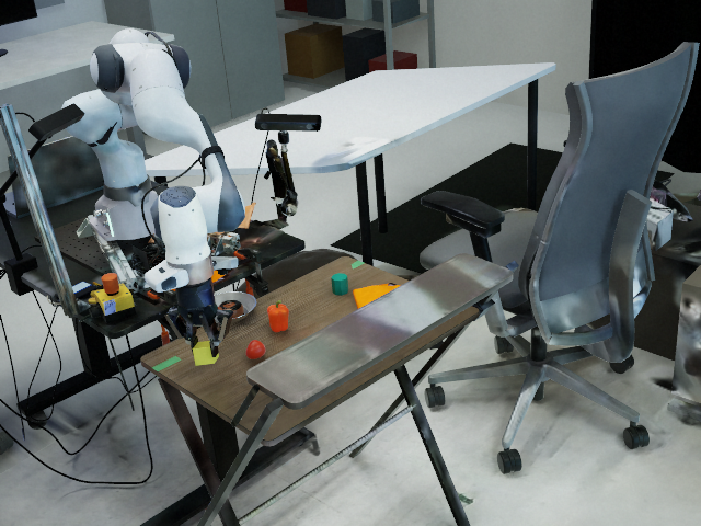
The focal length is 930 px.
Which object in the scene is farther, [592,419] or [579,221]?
[592,419]

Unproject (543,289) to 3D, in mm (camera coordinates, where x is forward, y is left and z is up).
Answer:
(2436, -507, -70)

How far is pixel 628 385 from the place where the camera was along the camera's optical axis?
2953 mm

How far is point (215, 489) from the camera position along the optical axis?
2.02 meters

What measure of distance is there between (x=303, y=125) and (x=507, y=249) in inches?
29.65

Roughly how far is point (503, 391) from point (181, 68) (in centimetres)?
152.3

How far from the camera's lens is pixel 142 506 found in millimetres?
2649

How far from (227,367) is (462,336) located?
1.47 meters

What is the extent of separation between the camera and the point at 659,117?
225.7cm

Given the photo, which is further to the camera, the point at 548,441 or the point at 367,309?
the point at 548,441

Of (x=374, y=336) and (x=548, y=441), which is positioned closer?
(x=374, y=336)

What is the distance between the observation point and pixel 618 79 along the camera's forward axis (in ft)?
6.98

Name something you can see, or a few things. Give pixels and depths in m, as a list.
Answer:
- yellow block (202, 356): 1.901 m
- grey office chair (622, 138): 2.213 m
- bell pepper (278, 317): 2.055 m
- yellow emergency stop box (122, 307): 2.169 m

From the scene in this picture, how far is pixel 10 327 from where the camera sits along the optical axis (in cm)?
362.0

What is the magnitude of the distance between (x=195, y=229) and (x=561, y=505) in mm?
1337

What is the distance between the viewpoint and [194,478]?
273.4 centimetres

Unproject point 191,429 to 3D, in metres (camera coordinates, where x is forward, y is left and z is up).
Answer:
(2.012, 0.345, -0.360)

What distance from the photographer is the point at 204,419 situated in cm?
252.9
